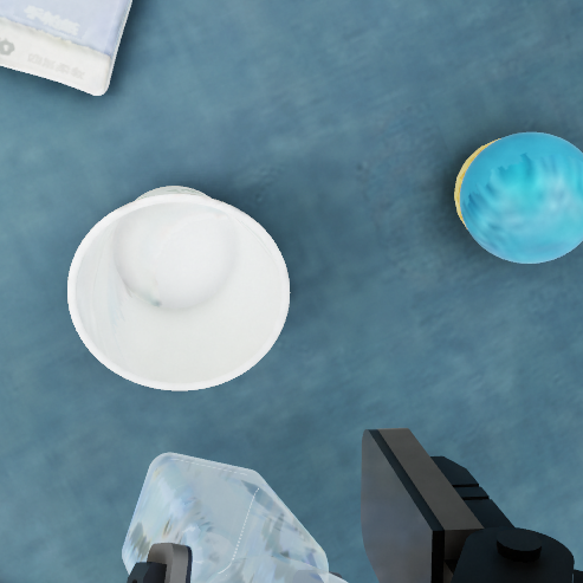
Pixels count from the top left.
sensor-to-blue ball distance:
328 mm
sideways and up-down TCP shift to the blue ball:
right by 132 mm; up by 22 mm
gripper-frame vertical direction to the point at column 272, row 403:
down
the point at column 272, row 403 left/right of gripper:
right
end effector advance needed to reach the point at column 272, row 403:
240 mm
